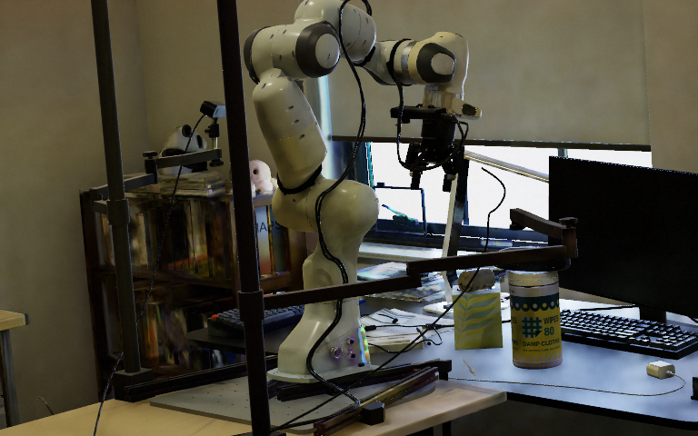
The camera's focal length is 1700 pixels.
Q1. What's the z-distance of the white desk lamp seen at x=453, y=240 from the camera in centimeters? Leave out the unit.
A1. 432

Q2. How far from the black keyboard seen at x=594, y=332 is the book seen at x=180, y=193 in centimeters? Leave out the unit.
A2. 171

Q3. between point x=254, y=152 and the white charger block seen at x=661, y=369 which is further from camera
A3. point x=254, y=152

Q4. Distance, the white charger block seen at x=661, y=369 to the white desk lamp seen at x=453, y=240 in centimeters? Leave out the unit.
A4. 96

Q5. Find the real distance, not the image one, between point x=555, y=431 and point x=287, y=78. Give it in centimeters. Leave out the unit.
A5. 168

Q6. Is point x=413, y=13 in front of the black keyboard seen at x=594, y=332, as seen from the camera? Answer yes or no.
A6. no

